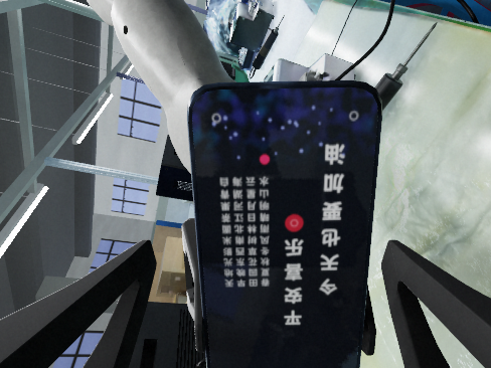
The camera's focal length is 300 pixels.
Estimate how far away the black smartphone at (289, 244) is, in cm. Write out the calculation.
Real size ≈ 7.4 cm
Endpoints: (197, 246), (371, 243)
Apparent size = sqrt((371 - 197)^2 + (246 - 243)^2) = 174 px
Depth = focal length * real size / apparent size = 300 * 7.4 / 174 = 12.8 cm
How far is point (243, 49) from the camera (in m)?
1.472
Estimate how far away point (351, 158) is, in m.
0.117
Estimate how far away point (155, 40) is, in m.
0.344
